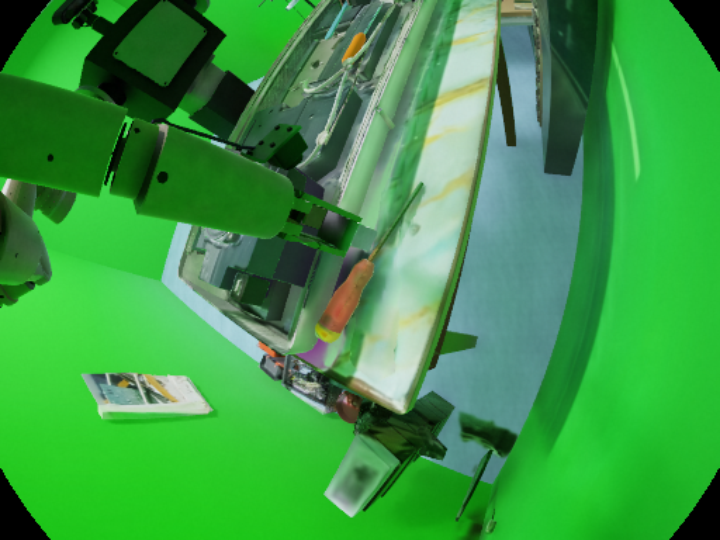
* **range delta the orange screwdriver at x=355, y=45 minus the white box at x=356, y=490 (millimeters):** -71
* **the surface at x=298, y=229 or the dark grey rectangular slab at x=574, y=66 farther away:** dark grey rectangular slab at x=574, y=66
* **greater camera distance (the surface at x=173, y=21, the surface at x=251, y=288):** surface at x=173, y=21
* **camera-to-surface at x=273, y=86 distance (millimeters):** 531
